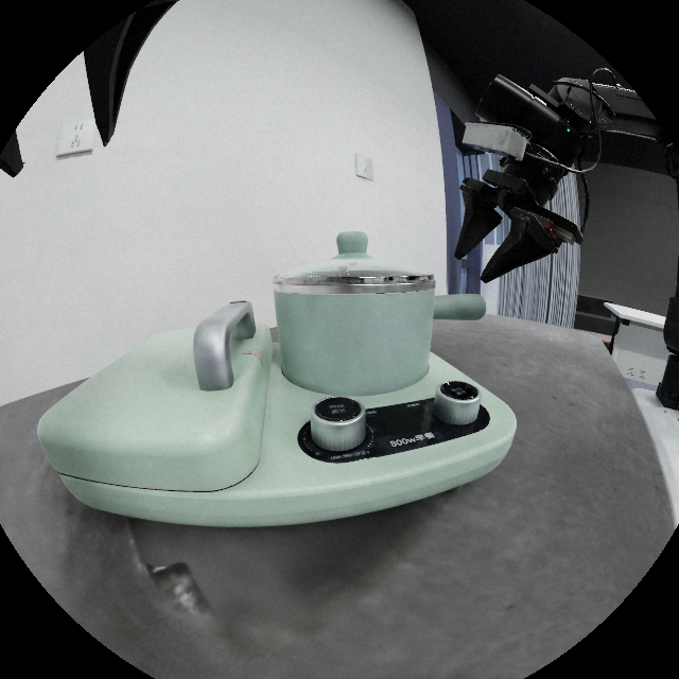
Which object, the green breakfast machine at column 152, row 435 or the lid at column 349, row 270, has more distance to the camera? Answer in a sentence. Between the green breakfast machine at column 152, row 435 and the lid at column 349, row 270, the object deeper in the scene is the lid.
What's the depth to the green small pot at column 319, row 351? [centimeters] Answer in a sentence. The green small pot at column 319, row 351 lies at roughly 20.3 centimeters from the camera.
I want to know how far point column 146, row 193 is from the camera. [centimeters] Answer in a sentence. The distance from the camera to point column 146, row 193 is 38.3 centimeters.
